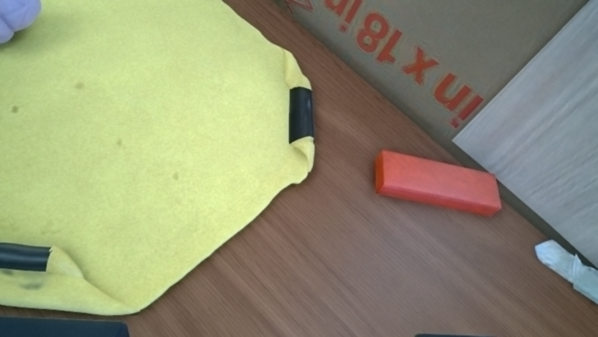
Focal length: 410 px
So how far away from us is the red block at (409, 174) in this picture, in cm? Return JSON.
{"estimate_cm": 27.6}
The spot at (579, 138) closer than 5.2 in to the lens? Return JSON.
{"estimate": false}
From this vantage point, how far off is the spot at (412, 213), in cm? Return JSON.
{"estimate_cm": 27.7}
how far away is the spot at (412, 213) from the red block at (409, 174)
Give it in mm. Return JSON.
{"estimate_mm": 27}
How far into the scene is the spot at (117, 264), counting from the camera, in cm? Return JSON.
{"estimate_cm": 21.3}
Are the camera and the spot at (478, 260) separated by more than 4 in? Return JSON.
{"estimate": true}
